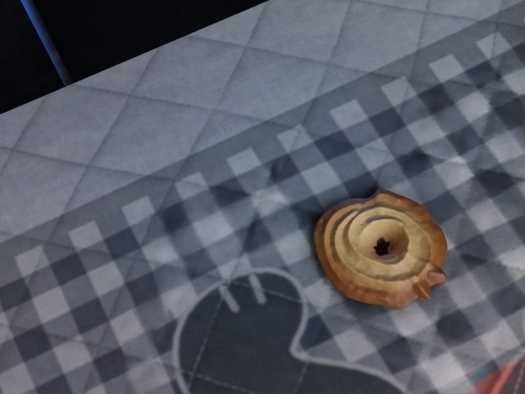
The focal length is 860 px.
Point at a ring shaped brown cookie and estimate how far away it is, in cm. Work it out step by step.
Position in the image: (372, 246)
Edges: (324, 270), (442, 231)
Apparent size = √((442 − 324)² + (270 − 231)²) = 124 px
True size ≈ 4.3 cm
Distance from the camera = focal length × true size / apparent size = 860 × 4.3 / 124 = 29.8 cm
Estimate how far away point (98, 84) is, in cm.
33.6
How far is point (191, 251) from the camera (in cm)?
30.1
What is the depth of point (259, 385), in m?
0.278
